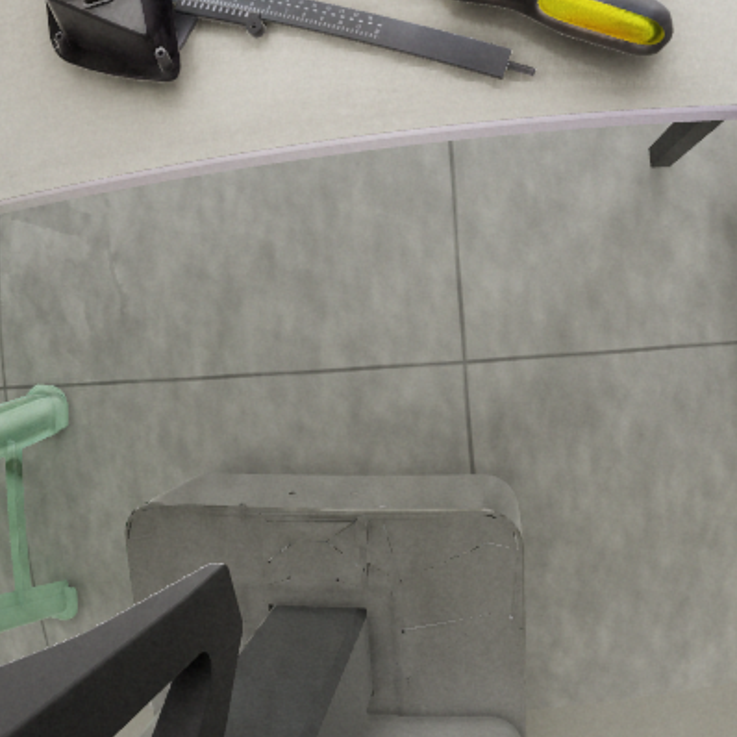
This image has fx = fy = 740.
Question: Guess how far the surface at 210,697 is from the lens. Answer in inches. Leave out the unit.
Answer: 4.0

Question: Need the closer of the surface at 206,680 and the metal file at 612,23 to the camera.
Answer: surface at 206,680

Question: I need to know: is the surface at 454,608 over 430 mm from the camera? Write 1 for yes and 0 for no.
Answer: 1

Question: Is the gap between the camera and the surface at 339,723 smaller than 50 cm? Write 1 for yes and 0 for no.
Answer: 0

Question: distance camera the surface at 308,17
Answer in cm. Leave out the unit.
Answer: 34.2

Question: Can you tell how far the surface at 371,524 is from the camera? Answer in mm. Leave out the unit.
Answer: 848

